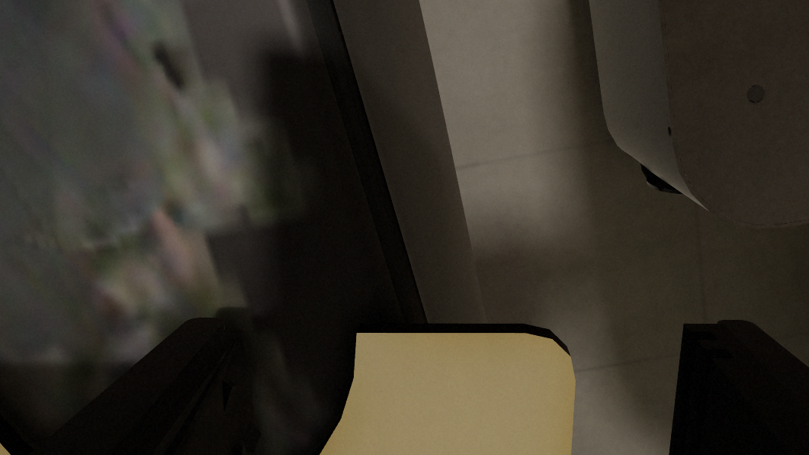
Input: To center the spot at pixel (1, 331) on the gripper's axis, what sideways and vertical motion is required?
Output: 55 millimeters to the left and 2 millimeters up.
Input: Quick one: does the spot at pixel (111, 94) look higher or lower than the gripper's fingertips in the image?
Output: Higher.
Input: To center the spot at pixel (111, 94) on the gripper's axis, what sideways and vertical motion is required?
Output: 38 millimeters to the left and 29 millimeters up.
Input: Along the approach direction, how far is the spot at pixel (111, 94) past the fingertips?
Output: 12 millimeters.
